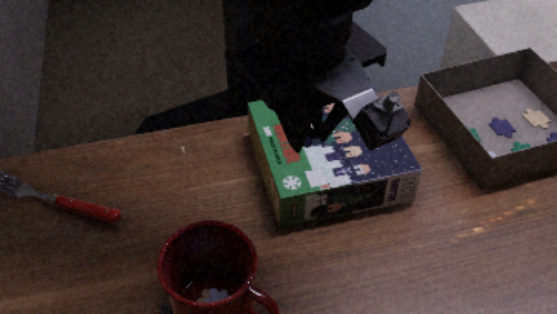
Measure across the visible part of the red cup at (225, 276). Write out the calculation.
Real size ≈ 8.4 cm
Edges: (169, 298), (258, 264)
Size in pixels = √((258 − 169)² + (298 − 264)²) = 95 px
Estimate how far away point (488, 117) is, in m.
0.734
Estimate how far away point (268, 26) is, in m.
0.403
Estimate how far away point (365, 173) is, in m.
0.619
